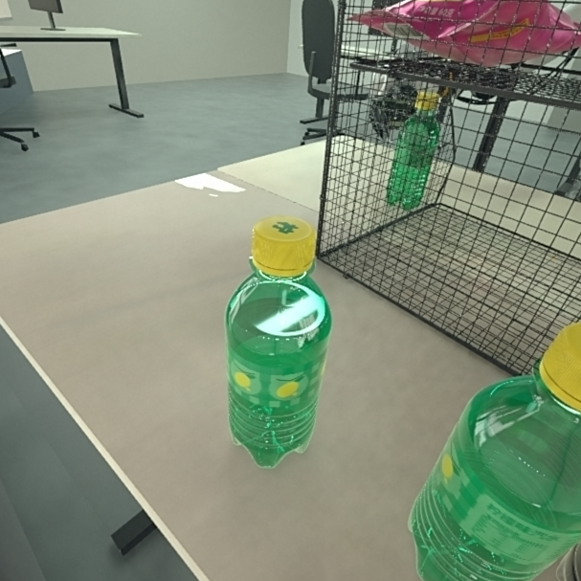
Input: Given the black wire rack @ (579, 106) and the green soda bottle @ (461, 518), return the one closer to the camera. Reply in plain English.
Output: That would be the green soda bottle.
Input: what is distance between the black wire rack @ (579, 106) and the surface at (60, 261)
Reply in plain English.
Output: roughly 47.6 cm
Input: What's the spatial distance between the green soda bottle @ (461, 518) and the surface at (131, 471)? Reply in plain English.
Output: Close to 19.2 cm.
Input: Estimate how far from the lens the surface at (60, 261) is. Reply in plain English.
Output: It's about 42.8 cm away.
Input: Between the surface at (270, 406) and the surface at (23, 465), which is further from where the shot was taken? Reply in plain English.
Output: The surface at (23, 465) is more distant.
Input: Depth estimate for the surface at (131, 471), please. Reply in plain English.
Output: The depth is 24.3 cm.
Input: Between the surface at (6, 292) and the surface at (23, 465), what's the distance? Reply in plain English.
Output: Around 89.8 cm.
